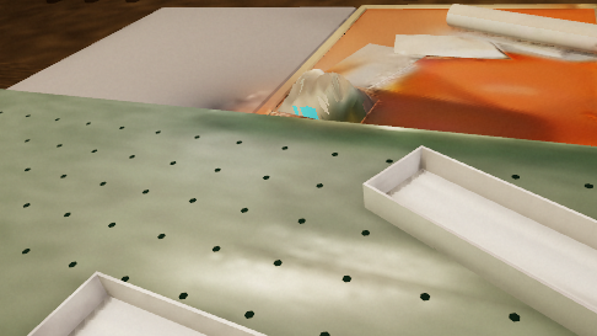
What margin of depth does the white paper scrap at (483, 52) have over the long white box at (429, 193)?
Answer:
25.5 cm
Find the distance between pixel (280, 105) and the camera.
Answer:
52.2 cm
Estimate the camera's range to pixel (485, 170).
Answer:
31.0 cm
